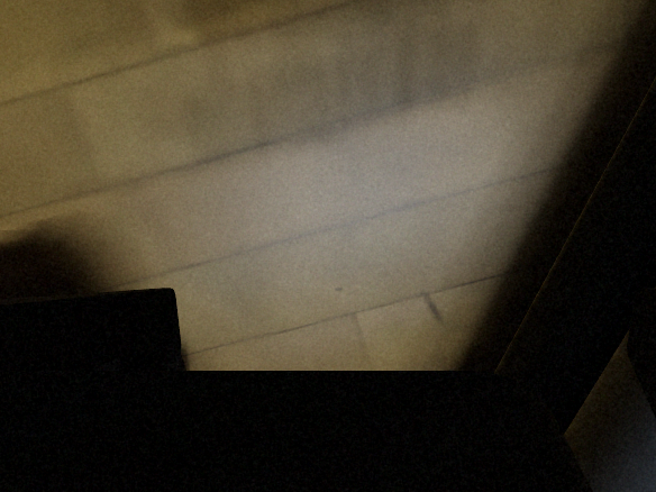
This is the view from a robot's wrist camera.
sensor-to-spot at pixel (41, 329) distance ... 70 mm
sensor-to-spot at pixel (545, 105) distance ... 333 mm
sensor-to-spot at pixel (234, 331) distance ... 394 mm
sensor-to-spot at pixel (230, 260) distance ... 375 mm
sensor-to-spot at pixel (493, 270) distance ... 373 mm
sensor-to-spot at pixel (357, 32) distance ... 322 mm
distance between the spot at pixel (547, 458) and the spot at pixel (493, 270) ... 360 mm
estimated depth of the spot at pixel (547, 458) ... 26 mm
